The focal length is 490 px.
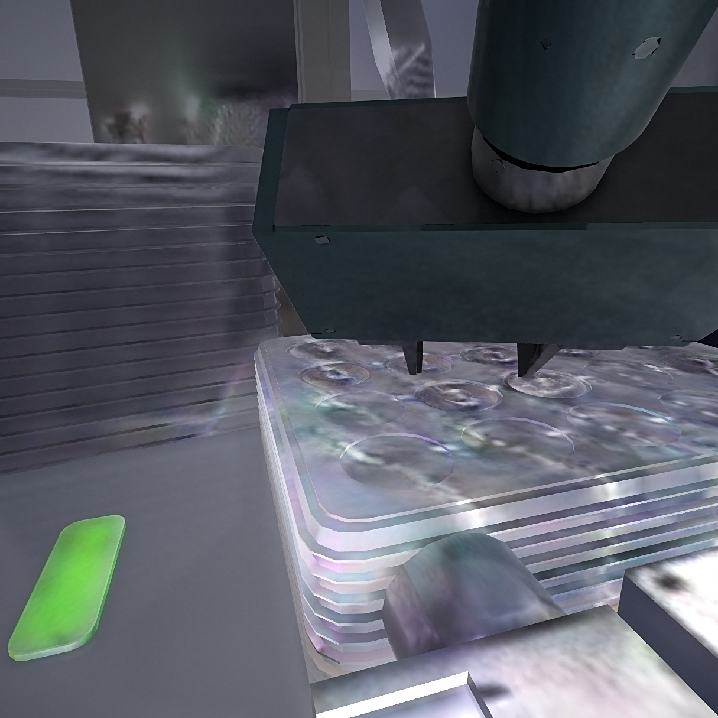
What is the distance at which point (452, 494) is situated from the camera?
0.189m

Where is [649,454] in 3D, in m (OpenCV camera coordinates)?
(0.127, 0.042, 0.215)

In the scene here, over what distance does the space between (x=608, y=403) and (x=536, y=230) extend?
7.19 inches

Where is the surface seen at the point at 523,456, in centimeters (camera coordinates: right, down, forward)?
(7.3, 4.3, 21.8)

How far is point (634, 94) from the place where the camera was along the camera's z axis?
0.086 meters

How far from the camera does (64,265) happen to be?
1.157ft

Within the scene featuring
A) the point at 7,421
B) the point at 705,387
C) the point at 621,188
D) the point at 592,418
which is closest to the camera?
the point at 621,188

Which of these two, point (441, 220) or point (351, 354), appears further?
point (351, 354)

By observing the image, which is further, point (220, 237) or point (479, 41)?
point (220, 237)

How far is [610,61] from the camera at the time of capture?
0.079m

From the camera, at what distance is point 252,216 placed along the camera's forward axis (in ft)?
1.304

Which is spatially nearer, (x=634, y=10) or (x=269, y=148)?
(x=634, y=10)

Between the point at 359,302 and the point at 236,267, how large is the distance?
0.853 ft

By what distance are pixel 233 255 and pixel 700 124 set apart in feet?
1.094

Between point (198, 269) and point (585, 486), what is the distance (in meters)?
0.319

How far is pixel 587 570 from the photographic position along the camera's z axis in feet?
0.661

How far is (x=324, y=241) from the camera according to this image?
5.23 inches

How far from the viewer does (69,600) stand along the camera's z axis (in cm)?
24.6

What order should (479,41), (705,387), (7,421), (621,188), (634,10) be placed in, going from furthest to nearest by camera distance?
(7,421) > (705,387) > (621,188) > (479,41) > (634,10)

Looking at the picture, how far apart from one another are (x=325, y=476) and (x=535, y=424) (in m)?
0.114

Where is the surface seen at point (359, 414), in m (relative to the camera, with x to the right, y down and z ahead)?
(0.000, 0.030, 0.264)

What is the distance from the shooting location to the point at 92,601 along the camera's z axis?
0.246m

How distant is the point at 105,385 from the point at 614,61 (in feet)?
1.294
